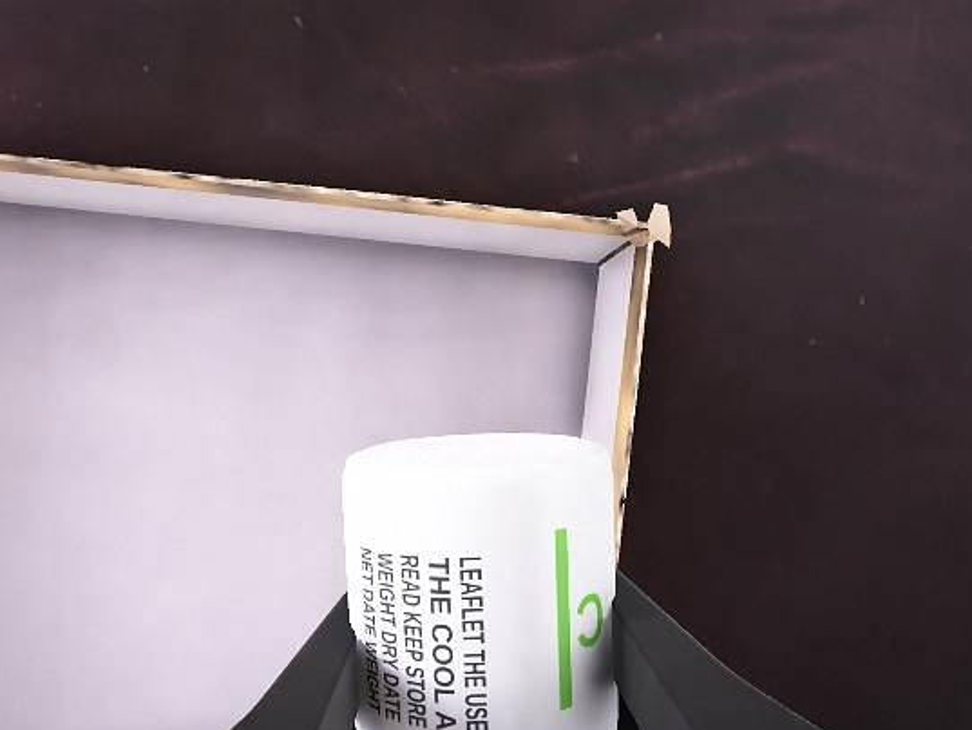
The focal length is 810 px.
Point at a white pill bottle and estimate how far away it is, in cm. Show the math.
Pixel: (500, 513)
Edges: (356, 653), (611, 650)
Span in pixels = √((611 - 356)² + (653 - 650)²) = 255 px
Real span ≈ 2.9 cm
Distance = focal length × real span / span in pixels = 810 × 2.9 / 255 = 9.2 cm
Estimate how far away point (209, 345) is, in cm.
19.5
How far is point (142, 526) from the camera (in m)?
0.20
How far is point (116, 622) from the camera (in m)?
0.20
